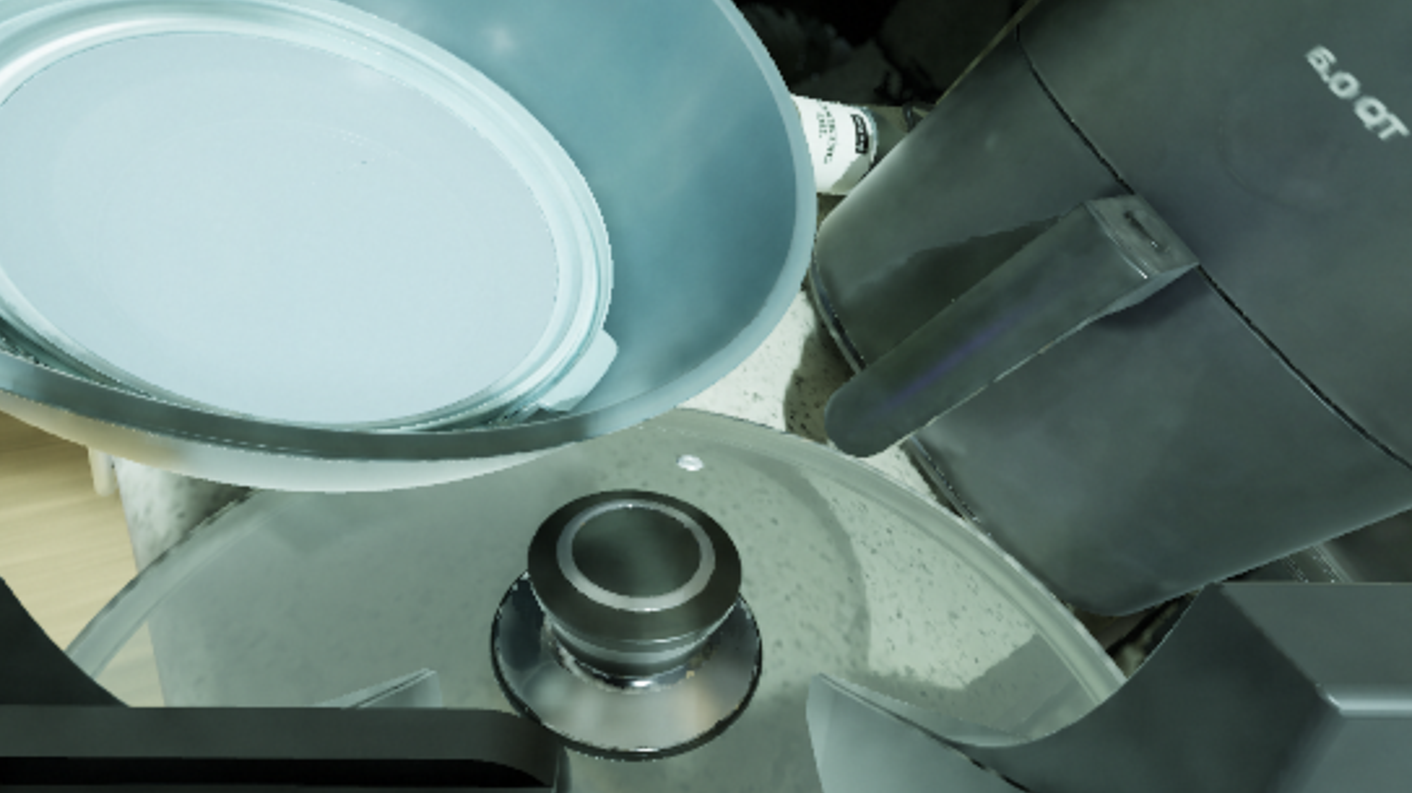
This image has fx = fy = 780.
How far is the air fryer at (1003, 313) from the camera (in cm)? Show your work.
Physical size ~ 23.4 cm
Endpoints: (868, 176), (1253, 567)
Size in pixels = sqrt((1253 - 868)**2 + (567 - 176)**2) = 549 px
Depth = focal length * physical size / size in pixels = 780 * 23.4 / 549 = 33.2 cm
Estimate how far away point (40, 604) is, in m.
0.908
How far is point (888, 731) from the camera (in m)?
0.111
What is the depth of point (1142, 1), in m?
0.286
